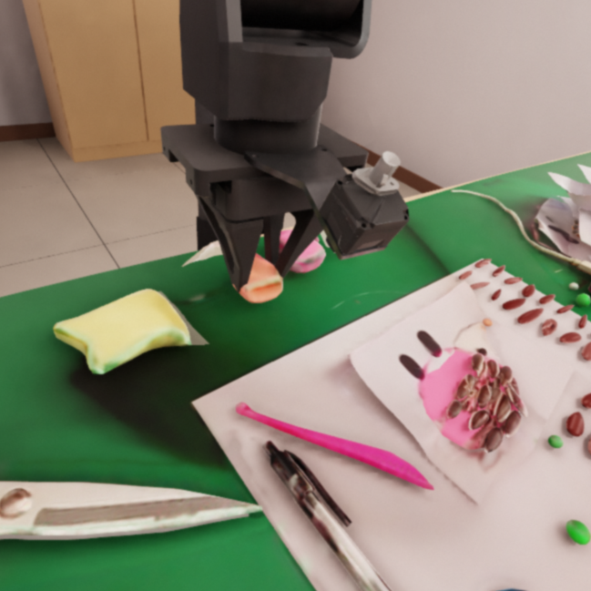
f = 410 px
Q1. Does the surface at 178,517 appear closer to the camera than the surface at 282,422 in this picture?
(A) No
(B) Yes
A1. B

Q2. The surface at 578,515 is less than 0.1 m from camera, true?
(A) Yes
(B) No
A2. B

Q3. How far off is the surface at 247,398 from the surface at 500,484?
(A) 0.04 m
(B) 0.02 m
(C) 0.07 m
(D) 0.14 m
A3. D

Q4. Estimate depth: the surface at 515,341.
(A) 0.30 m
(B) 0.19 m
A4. A

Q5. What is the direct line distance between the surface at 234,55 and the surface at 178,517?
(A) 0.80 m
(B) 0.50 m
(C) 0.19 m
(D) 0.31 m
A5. C

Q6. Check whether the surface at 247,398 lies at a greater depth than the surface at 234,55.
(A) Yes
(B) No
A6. A

